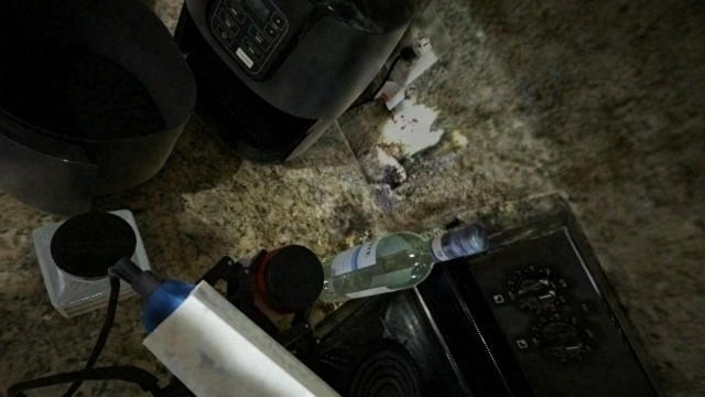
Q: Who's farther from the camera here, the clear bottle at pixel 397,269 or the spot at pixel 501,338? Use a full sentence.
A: Seen from the camera, of the clear bottle at pixel 397,269 and the spot at pixel 501,338 the further one is the spot at pixel 501,338.
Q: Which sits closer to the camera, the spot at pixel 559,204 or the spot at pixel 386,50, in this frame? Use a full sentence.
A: The spot at pixel 559,204 and the spot at pixel 386,50 differ in depth, and the closer of them is the spot at pixel 386,50.
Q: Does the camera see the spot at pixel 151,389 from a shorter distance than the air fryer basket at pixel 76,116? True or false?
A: true
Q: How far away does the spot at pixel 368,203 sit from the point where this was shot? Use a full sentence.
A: The picture puts the spot at pixel 368,203 at a depth of 694 mm.
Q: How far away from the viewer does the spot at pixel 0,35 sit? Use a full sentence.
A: The spot at pixel 0,35 lies at roughly 369 mm from the camera.
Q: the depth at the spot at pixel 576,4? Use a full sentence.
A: Looking through the camera, the spot at pixel 576,4 is about 392 mm away.
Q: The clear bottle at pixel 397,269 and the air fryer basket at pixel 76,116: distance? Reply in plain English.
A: Straight-line distance, the clear bottle at pixel 397,269 to the air fryer basket at pixel 76,116: 439 mm.
